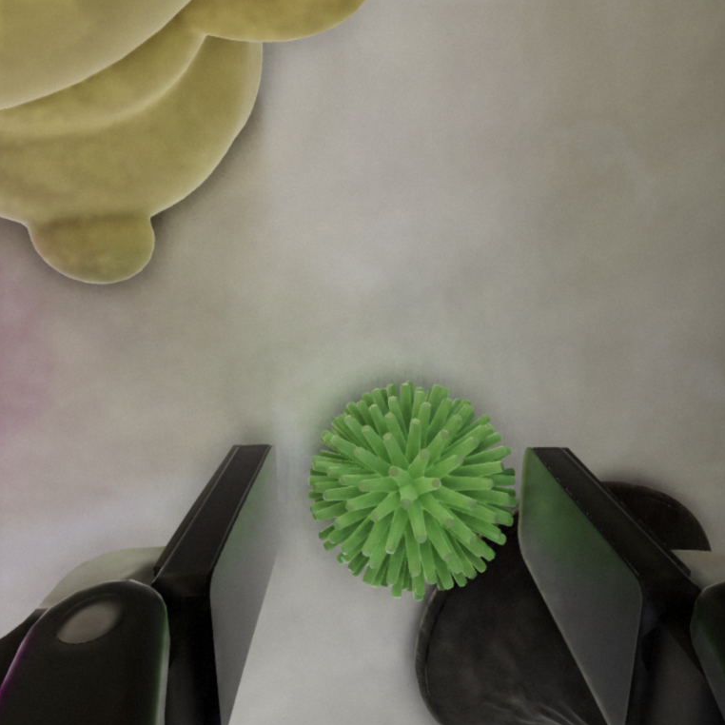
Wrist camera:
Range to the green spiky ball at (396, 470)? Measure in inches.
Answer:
about 2.9 in
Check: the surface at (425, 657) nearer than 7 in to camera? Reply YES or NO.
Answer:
YES
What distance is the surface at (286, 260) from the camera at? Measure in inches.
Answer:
about 3.7 in
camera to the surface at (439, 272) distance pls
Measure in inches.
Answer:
about 4.0 in
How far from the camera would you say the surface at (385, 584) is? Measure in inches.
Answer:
about 3.5 in
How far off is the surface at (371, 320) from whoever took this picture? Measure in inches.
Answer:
about 4.0 in
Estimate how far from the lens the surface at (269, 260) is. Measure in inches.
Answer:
about 3.7 in
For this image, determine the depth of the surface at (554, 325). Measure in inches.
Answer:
about 4.4 in
